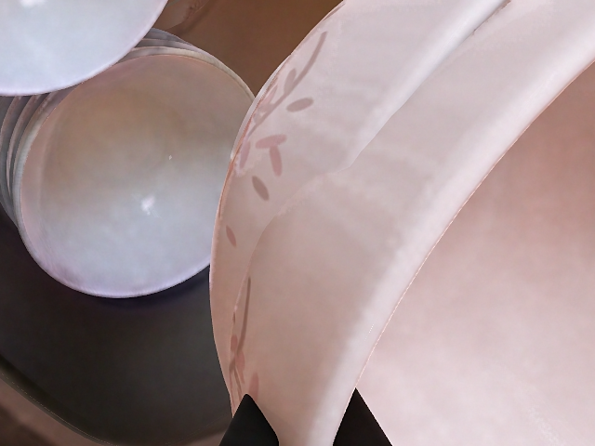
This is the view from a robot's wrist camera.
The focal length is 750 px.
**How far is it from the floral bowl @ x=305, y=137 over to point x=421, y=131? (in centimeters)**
~2.0 cm

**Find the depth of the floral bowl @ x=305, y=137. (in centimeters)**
~9.0 cm

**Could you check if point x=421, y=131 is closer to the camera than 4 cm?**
No

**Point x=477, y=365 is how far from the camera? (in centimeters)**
~15.9 cm

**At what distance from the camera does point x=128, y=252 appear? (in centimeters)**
~36.4 cm

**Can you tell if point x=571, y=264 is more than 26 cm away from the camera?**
No

